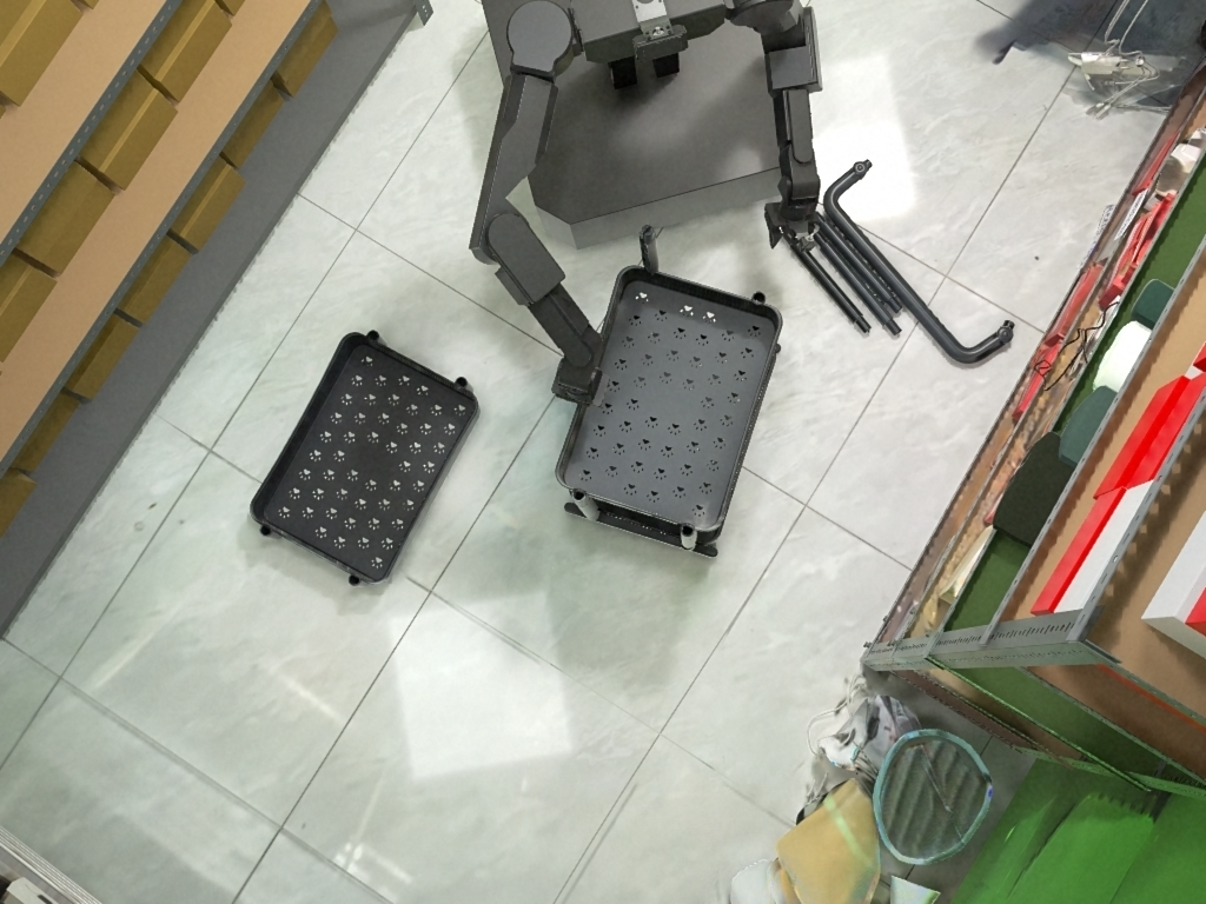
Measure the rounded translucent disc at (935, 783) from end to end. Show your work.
Actual size ≈ 27.6 cm
Edges: (898, 859), (959, 738)
Size in the image = √((959 − 898)² + (859 − 738)²) = 136 px
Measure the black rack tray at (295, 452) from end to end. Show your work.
Actual size ≈ 49.1 cm
Edges: (313, 554), (418, 363)
Size in the image = √((418 − 313)² + (554 − 363)²) = 218 px
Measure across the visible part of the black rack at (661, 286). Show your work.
Actual size ≈ 47.5 cm
Edges: (634, 510), (705, 285)
Size in the image = √((705 − 634)² + (510 − 285)²) = 236 px
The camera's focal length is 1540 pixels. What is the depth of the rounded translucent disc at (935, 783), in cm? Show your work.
Distance from the camera = focal length × actual size ÷ size in the image = 1540 × 27.6 ÷ 136 = 312.5 cm
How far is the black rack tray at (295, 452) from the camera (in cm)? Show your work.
Distance from the camera = focal length × actual size ÷ size in the image = 1540 × 49.1 ÷ 218 = 346.9 cm
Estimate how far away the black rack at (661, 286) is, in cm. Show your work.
Distance from the camera = focal length × actual size ÷ size in the image = 1540 × 47.5 ÷ 236 = 310.0 cm
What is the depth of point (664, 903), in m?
3.309
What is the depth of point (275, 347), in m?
3.527
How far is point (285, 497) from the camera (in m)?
3.477
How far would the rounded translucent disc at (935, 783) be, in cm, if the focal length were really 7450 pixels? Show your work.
Distance from the camera = focal length × actual size ÷ size in the image = 7450 × 27.6 ÷ 136 = 1511.9 cm
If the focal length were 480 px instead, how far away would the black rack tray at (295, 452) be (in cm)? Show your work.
Distance from the camera = focal length × actual size ÷ size in the image = 480 × 49.1 ÷ 218 = 108.1 cm
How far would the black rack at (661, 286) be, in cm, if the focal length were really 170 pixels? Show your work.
Distance from the camera = focal length × actual size ÷ size in the image = 170 × 47.5 ÷ 236 = 34.2 cm
